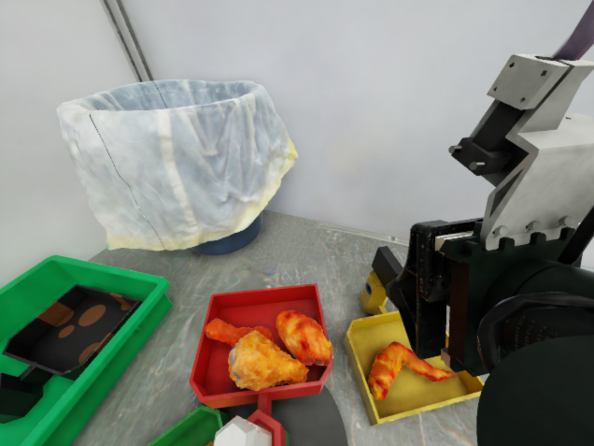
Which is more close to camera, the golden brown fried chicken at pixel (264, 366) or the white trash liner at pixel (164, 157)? golden brown fried chicken
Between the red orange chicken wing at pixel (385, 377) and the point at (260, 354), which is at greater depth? red orange chicken wing at pixel (385, 377)
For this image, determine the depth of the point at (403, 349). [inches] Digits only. 9.7
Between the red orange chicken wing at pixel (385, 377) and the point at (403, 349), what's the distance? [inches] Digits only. 1.8
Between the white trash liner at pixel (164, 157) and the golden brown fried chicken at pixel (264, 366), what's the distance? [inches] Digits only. 9.6
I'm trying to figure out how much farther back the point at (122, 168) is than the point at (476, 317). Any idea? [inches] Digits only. 4.8
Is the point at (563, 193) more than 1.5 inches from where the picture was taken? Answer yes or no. Yes
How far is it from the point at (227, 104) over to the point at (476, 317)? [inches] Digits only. 11.6
